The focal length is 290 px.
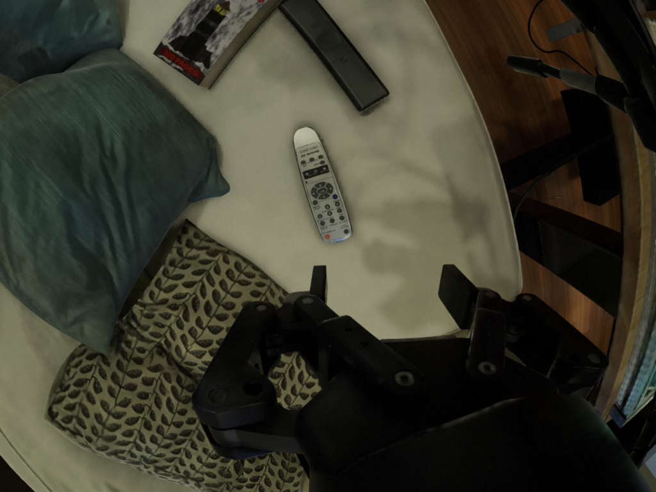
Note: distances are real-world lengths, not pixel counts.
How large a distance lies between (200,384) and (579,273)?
1.563 ft

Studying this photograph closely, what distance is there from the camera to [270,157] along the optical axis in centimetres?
38.7

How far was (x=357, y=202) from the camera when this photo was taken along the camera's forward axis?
1.333 feet

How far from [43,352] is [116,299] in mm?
169

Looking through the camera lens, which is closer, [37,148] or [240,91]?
[37,148]

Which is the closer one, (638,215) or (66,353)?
(638,215)

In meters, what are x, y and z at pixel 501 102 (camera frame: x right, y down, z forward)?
(0.589, -0.484, 0.781)

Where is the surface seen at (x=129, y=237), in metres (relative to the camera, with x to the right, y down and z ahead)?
(-0.242, -0.011, 0.299)

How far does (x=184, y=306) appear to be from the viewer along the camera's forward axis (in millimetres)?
341

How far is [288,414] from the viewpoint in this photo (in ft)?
0.236

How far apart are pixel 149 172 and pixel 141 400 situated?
0.289 m

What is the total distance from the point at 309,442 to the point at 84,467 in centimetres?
46.7

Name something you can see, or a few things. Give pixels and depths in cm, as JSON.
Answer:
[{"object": "silver remote control", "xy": [334, 226], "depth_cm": 40.4}, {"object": "teal pillow", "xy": [71, 254], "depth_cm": 24.2}, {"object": "black handset", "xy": [355, 73], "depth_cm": 32.1}]

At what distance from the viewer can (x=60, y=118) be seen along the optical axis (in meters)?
0.213

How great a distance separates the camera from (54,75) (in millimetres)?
212

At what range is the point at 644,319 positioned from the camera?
195 millimetres

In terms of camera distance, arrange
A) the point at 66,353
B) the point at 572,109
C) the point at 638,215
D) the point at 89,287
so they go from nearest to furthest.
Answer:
1. the point at 638,215
2. the point at 89,287
3. the point at 66,353
4. the point at 572,109

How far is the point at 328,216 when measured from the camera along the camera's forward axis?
39.7 cm
